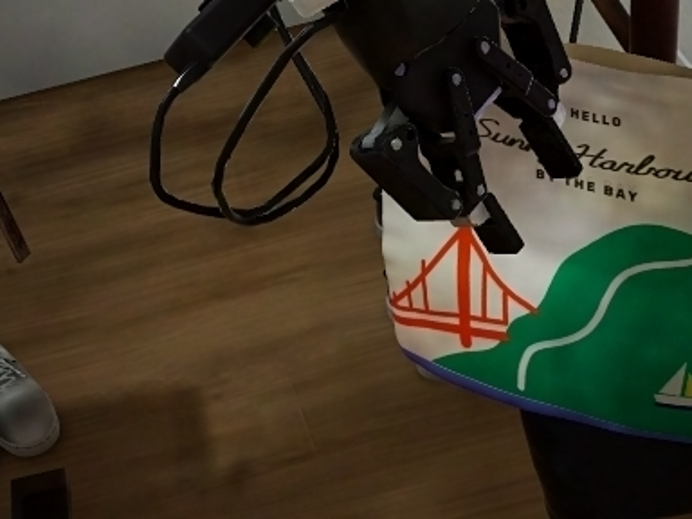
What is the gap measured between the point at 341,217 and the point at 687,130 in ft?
4.40

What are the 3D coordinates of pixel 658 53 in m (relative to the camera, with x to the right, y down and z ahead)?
(0.236, -0.156, 1.064)

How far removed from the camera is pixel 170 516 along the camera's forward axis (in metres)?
1.93

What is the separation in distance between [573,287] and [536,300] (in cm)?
3.4

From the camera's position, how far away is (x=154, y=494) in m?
1.96

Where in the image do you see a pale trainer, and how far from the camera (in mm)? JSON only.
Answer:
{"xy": [8, 402], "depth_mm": 2039}

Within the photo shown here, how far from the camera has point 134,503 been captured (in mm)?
1954

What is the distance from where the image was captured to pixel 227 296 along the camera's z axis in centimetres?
222.9

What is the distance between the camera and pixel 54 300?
7.451 feet

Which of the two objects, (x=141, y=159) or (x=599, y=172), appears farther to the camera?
(x=141, y=159)

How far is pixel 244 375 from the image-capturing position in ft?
6.90

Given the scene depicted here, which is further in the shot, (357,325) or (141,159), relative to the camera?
(141,159)

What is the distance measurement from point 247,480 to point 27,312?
0.52 m

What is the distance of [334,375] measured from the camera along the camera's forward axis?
2081 millimetres

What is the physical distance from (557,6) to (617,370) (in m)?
1.02

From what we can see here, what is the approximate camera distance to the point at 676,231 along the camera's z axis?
3.488 ft

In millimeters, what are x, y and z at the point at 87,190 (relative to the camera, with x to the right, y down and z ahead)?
(-446, -120, 2463)

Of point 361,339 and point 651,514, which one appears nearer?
point 651,514
